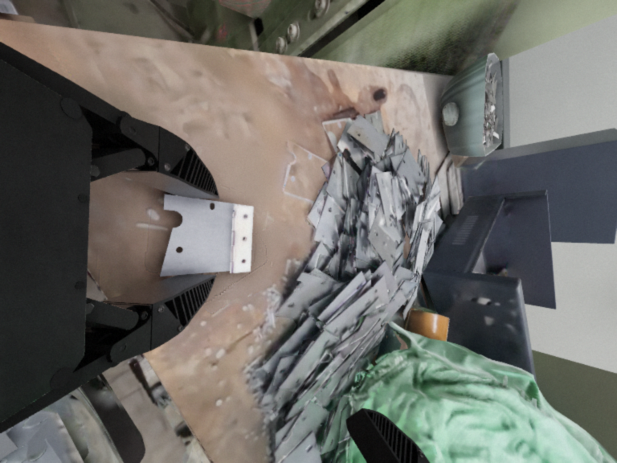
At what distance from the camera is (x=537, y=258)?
57.5cm

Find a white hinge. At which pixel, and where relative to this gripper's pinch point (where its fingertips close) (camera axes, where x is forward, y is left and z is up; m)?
[245, 251], offset (0.021, -0.025, -0.014)

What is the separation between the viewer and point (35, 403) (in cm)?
6.7

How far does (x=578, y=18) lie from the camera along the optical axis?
0.527 metres

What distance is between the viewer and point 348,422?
0.556ft

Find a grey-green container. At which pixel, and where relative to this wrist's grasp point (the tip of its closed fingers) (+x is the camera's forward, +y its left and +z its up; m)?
(463,92), offset (0.333, -0.427, 0.314)

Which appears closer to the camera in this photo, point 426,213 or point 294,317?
point 294,317

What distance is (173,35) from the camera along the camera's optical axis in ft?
2.308

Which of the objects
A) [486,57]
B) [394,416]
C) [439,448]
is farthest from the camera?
[486,57]

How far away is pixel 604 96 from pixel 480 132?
1.203m

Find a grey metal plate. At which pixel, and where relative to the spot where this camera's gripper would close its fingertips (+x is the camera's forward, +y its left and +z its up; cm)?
(204, 247), offset (0.1, 0.1, -0.9)

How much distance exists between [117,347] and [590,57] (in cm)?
186.7

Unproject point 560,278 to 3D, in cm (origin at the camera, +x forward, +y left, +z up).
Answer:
(135.0, -149.8, -28.0)

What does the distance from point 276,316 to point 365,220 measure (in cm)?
14.9

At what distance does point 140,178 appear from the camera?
12.1 cm

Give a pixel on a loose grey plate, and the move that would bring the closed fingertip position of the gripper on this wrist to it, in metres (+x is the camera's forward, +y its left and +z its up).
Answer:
(387, 234), offset (0.113, -0.181, 0.000)

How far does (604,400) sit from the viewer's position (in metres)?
0.573

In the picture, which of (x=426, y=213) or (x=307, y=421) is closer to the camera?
(x=307, y=421)

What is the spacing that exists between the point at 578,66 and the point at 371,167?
5.224 feet

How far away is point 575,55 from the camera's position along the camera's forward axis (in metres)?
1.066

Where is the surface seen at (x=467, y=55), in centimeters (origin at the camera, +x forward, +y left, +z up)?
(60.9, -42.8, 47.1)
